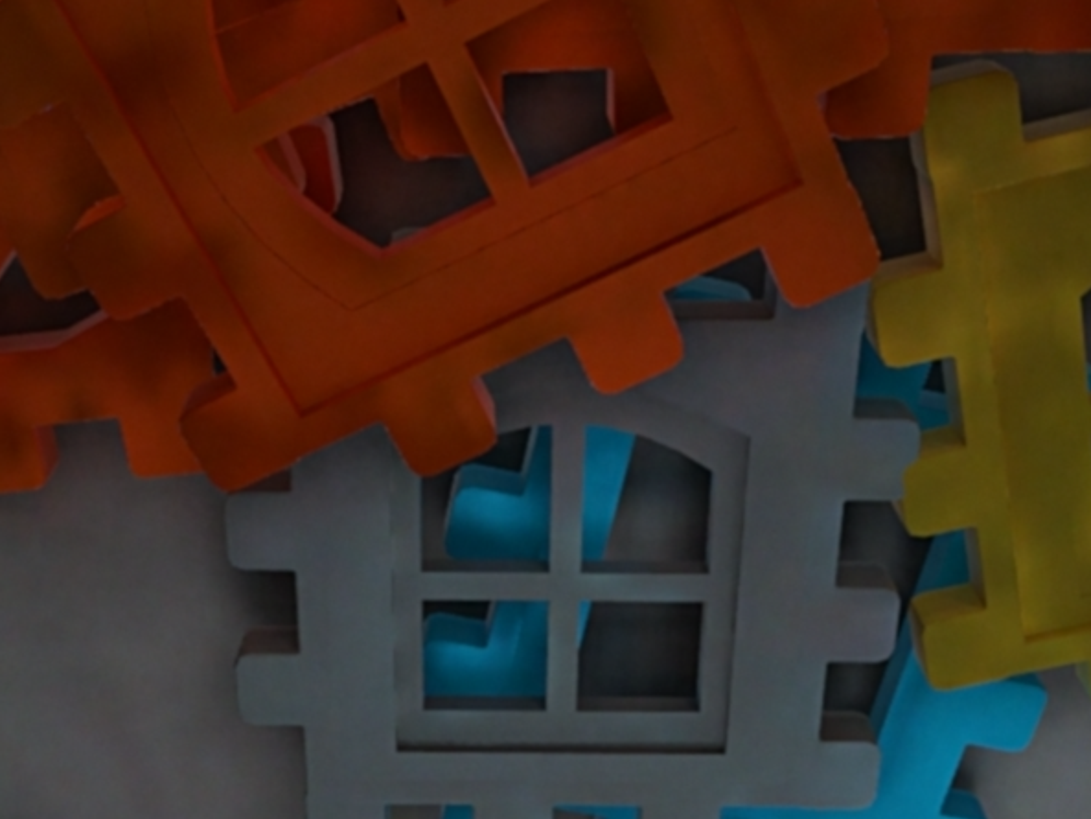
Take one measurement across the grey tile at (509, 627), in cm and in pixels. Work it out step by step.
True size ≈ 5.1 cm
Opposite edges: (237, 711), (840, 525)
Apparent size = √((840 − 237)² + (711 − 525)²) = 631 px
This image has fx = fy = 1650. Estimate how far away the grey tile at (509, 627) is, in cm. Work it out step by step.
Depth = focal length × true size ÷ apparent size = 1650 × 5.1 ÷ 631 = 13.3 cm
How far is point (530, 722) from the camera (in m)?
0.139
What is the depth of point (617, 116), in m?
0.111
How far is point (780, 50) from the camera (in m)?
0.104
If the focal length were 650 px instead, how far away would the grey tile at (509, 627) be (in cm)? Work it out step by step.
Depth = focal length × true size ÷ apparent size = 650 × 5.1 ÷ 631 = 5.3 cm
